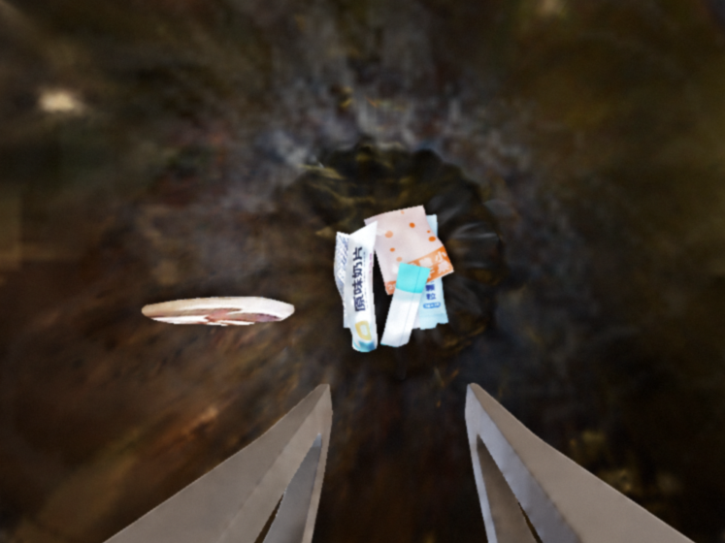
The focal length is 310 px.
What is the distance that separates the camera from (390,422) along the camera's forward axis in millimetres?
237

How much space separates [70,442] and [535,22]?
23.6 cm

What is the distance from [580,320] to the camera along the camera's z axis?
17.2 cm

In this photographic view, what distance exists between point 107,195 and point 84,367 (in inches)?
2.91

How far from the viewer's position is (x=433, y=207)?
0.855ft

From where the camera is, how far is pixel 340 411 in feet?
0.803

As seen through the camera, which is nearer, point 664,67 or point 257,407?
point 664,67

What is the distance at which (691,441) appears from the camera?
0.366 feet

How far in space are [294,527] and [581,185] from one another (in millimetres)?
181

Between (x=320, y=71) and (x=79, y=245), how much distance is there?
0.128 metres

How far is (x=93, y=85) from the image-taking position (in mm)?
111

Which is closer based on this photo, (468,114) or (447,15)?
(447,15)

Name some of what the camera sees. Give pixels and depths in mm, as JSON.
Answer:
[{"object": "snack packet", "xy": [412, 239], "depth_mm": 250}]

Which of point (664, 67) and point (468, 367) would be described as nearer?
point (664, 67)

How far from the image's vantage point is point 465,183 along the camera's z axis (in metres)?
0.239

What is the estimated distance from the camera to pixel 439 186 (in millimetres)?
251

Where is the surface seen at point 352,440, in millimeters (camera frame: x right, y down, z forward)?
(-4, 119, 222)

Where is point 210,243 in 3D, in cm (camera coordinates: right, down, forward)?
(-9.1, -1.7, 20.5)
